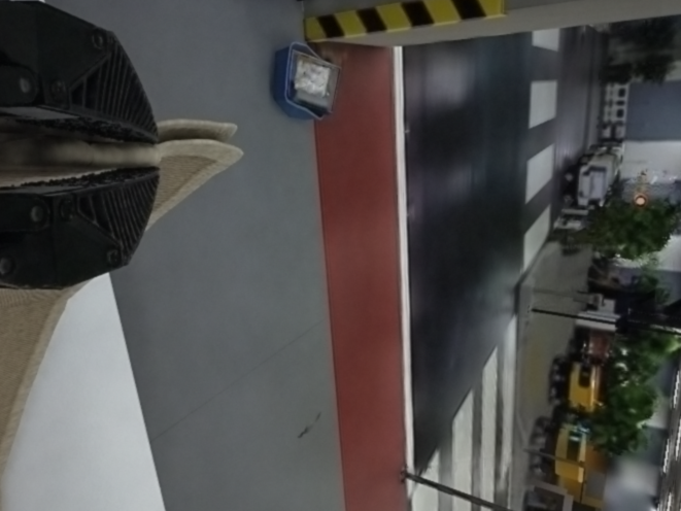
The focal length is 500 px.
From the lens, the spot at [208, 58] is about one hundred sixty centimetres away.
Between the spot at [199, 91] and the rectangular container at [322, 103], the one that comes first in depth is the spot at [199, 91].
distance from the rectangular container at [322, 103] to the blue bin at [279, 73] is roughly twenty-two centimetres
